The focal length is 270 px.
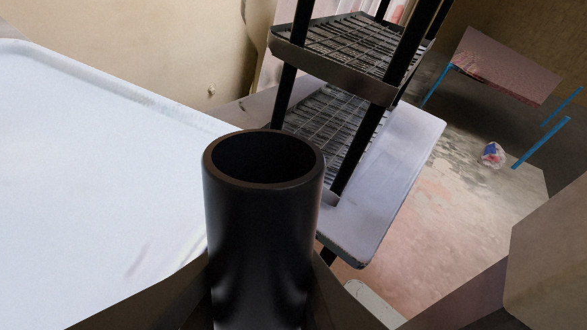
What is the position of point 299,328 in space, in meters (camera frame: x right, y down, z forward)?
(0.002, 0.056, 0.093)

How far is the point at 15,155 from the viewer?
189 millimetres

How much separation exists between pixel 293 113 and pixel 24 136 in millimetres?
675

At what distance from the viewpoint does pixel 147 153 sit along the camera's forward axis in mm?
227

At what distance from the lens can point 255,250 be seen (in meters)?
0.06

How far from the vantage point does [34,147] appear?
20.0 centimetres

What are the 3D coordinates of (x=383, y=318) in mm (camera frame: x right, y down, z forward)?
(267, 465, 839)

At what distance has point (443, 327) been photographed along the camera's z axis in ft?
1.41

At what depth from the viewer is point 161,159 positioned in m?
0.23

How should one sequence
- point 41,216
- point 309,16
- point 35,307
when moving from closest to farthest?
point 35,307
point 41,216
point 309,16

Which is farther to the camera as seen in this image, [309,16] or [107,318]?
[309,16]

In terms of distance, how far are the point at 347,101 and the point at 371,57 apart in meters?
0.37

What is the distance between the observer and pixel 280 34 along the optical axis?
533mm

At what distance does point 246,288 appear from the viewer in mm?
68

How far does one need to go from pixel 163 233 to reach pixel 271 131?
0.14m

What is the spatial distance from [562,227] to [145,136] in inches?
17.27

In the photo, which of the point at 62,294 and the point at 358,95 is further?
the point at 358,95

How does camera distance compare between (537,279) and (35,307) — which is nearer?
(35,307)

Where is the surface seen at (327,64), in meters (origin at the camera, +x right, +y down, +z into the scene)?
(0.057, -0.172, 0.462)

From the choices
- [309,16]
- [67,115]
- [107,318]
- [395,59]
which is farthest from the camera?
[309,16]

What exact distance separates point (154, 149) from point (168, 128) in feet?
0.12

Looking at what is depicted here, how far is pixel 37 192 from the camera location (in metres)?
0.17

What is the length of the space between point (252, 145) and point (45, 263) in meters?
0.16
